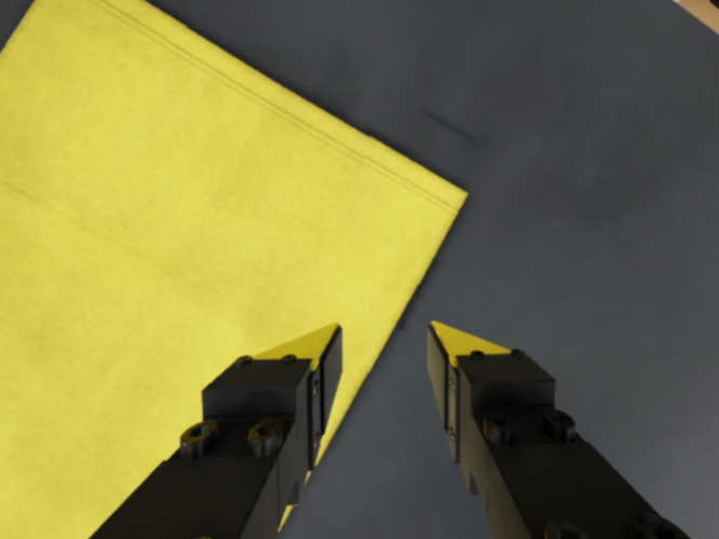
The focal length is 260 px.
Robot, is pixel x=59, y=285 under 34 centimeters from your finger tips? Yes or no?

Yes

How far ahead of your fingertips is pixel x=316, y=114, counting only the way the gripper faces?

About 80 millimeters along the axis.

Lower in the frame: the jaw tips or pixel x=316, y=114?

The jaw tips are lower in the frame.

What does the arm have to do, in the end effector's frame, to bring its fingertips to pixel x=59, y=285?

Move 205 millimeters left, 12 millimeters up and 71 millimeters forward.

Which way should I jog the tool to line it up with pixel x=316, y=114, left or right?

Should be left.

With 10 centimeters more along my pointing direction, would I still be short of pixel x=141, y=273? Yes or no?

No

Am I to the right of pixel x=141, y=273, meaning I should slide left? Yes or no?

Yes

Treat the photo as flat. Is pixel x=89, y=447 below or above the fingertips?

In the photo, pixel x=89, y=447 is below the fingertips.

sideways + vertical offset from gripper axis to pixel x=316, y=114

To line the gripper up with pixel x=316, y=114 in its own frame, it should move 46 millimeters left and 125 millimeters up.

